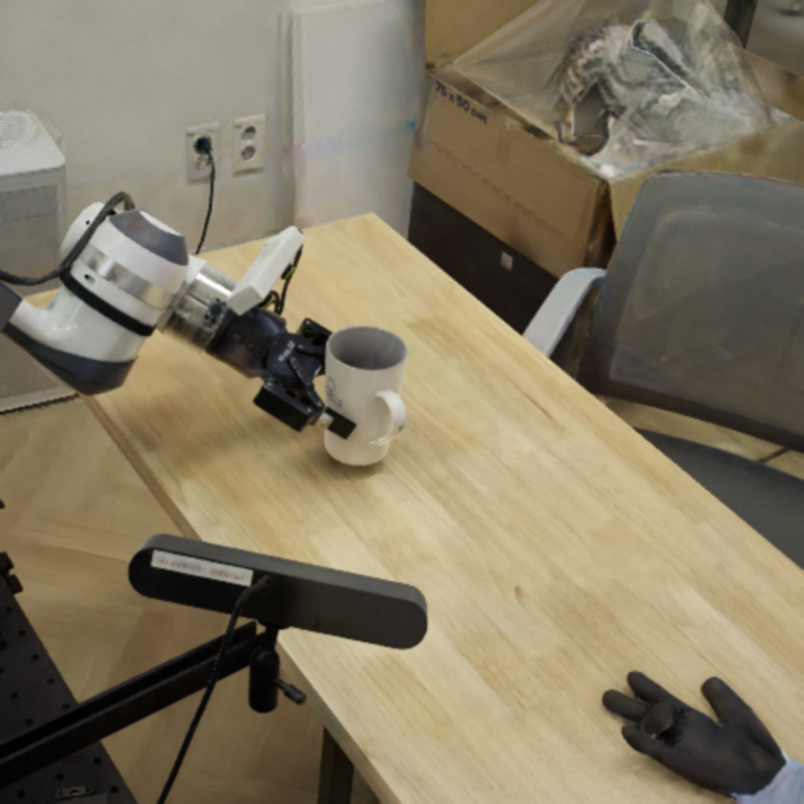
- How far off is the black glove @ (696,738) from the mug @ (371,355) (m)?
- approximately 0.51 m
- What would the mug measure tip to tip (m)?
- approximately 0.15 m
